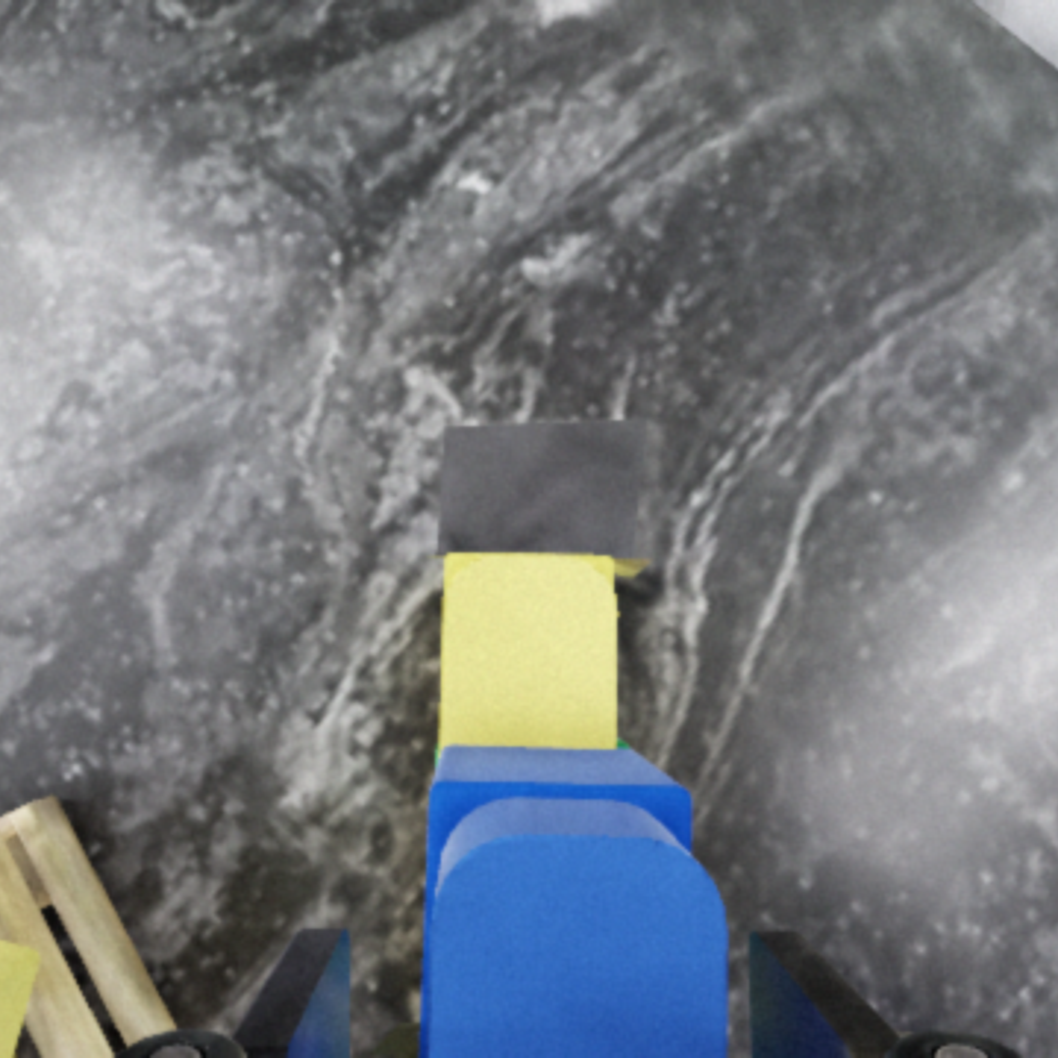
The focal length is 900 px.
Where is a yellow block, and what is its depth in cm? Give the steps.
Pixel: (515, 683)
Opposite edges: (542, 556), (542, 745)
Apparent size = 745 - 556 = 189 px
Real size ≈ 3.0 cm
Distance = focal length · real size / apparent size = 900 · 3.0 / 189 = 14.3 cm
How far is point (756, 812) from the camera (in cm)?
19.9
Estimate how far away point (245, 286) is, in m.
0.212
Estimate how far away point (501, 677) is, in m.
0.144
